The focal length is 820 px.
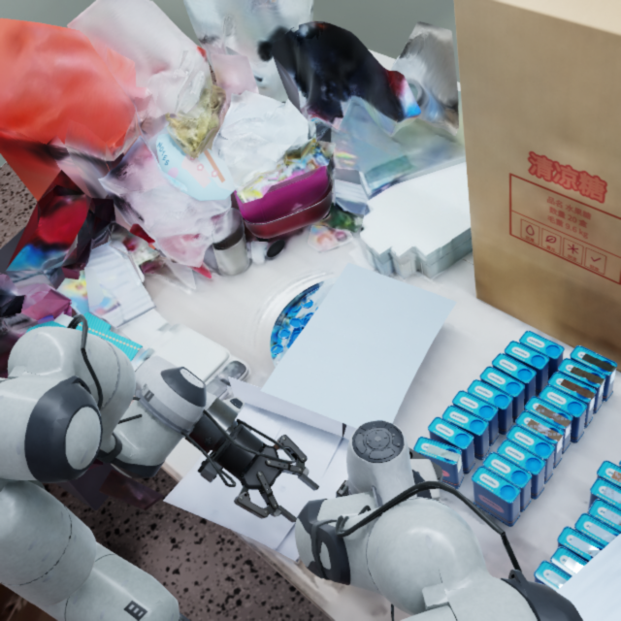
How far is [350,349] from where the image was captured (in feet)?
5.439

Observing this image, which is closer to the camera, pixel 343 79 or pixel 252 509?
pixel 252 509

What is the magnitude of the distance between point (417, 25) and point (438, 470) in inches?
49.06

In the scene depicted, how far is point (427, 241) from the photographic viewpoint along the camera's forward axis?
5.899 ft

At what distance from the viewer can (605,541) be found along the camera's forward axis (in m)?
1.299

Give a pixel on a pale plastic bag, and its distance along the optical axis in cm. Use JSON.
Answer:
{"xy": [139, 40], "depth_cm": 199.1}

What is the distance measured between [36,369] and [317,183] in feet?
3.468

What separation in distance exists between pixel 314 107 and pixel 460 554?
1558mm

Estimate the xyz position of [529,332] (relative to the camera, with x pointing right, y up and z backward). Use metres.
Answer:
(0.421, -0.042, -1.584)

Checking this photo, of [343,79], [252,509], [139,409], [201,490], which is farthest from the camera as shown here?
[343,79]

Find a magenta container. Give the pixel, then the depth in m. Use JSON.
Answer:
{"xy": [303, 208], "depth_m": 1.922}

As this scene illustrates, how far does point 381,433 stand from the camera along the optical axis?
3.558ft

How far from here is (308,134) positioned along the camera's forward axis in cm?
177.7

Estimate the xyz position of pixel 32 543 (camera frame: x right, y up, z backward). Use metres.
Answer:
(-0.307, -0.257, -0.908)

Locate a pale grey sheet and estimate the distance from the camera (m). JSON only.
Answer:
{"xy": [349, 350], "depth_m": 1.657}

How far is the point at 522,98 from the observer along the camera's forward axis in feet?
4.249

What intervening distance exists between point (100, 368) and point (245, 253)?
95.8cm

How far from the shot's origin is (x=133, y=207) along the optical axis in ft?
6.335

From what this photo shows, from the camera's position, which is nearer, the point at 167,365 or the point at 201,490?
the point at 167,365

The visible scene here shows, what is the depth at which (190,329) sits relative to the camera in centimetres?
183.3
